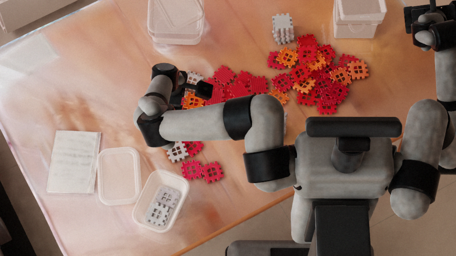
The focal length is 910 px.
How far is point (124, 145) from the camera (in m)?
2.465
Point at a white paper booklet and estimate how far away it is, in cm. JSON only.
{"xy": [75, 150], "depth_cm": 244.6}
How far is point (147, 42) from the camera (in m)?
2.601
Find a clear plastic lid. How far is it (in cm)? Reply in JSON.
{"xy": [123, 166], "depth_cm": 243.9}
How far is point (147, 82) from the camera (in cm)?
254.7
